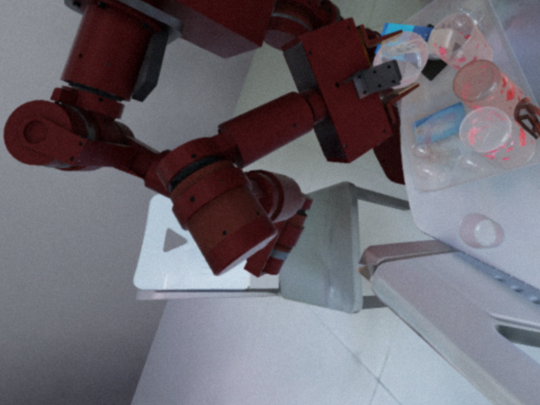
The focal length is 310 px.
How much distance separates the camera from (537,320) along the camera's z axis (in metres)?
0.347

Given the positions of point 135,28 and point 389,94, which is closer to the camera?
point 389,94

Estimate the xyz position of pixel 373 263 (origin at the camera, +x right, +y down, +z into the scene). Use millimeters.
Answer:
(130, 70, 385)

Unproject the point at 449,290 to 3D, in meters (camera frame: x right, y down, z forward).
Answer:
(0.209, 0.098, 0.358)

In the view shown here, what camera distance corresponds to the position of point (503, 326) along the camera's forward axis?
0.322 metres

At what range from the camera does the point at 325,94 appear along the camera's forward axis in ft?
0.976

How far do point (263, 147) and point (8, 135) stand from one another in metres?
0.350

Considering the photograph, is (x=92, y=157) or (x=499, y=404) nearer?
(x=499, y=404)

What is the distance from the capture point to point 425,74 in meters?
0.513

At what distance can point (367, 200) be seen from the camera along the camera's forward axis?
1.184 meters

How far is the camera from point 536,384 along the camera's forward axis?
0.258 m

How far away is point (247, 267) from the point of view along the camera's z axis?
1.696 ft

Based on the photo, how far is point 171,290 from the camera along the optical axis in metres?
1.129

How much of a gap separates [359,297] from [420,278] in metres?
0.690

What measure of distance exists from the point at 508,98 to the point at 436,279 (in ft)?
0.849

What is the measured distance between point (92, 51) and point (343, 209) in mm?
866

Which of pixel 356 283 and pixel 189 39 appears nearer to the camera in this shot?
pixel 189 39

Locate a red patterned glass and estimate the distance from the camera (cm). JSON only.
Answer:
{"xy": [500, 137], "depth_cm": 33.7}
